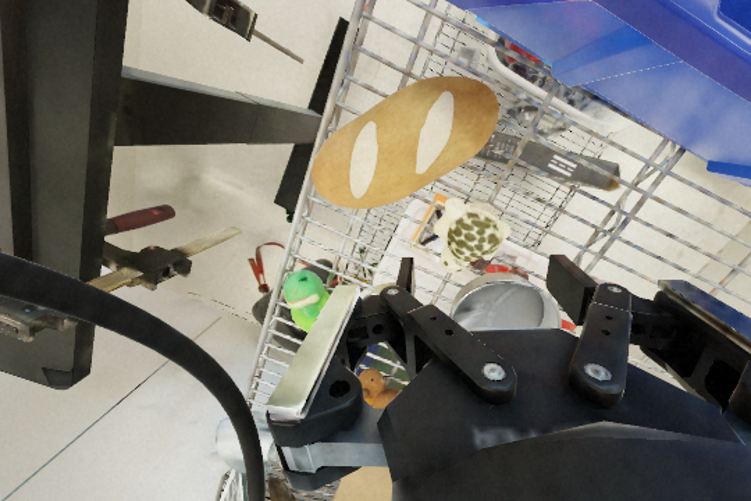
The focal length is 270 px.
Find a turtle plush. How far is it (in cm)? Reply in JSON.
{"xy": [469, 227], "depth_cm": 20.7}
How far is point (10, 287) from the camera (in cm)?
3.6
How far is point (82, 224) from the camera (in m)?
0.223
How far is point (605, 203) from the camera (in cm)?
22.4
